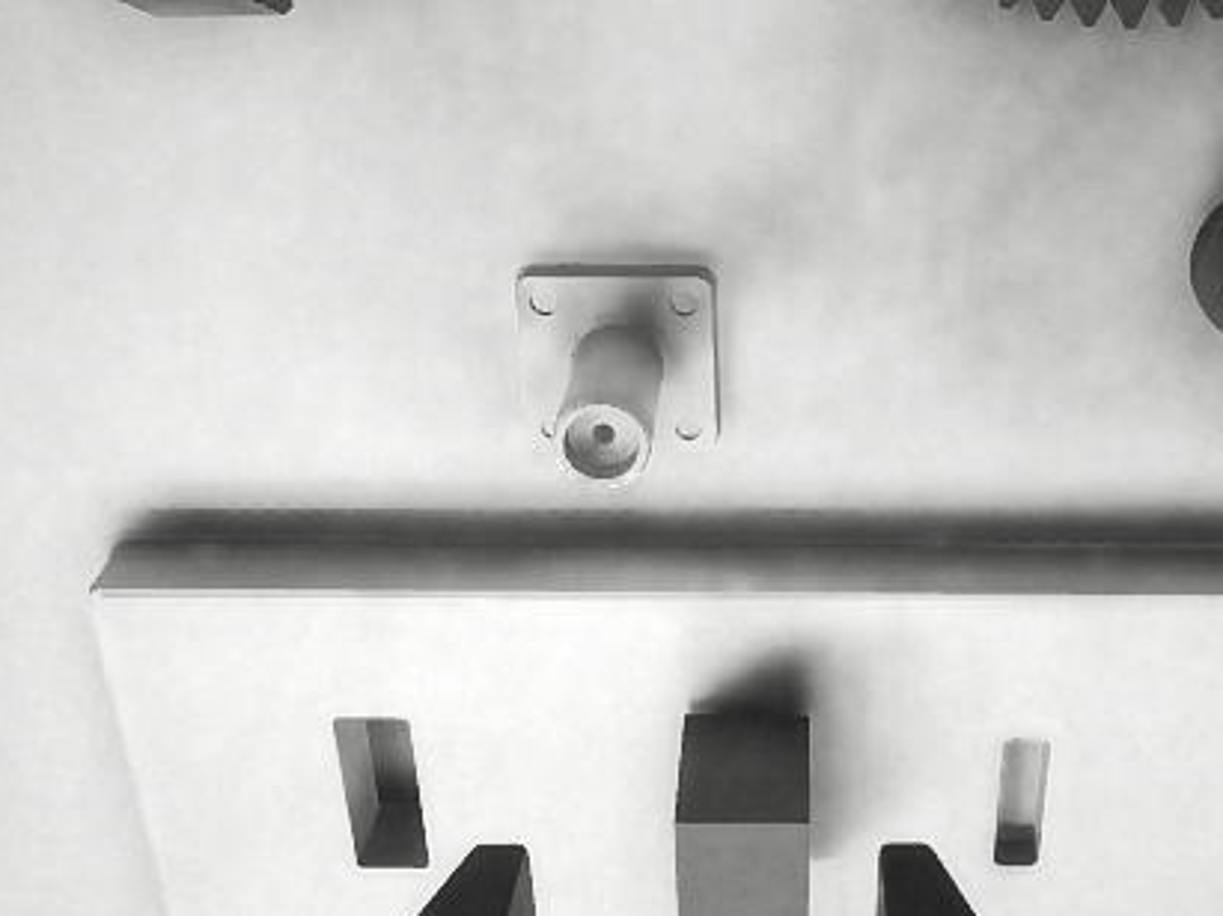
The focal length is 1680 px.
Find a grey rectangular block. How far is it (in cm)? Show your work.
Position in the image: (742, 822)
Endpoints: (676, 852), (809, 852)
Apparent span = 809 − 676 = 133 px
Real span ≈ 1.2 cm
Distance from the camera = focal length × real span / apparent span = 1680 × 1.2 / 133 = 15.2 cm
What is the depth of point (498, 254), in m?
0.148
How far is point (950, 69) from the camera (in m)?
0.139
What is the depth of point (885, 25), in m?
0.137
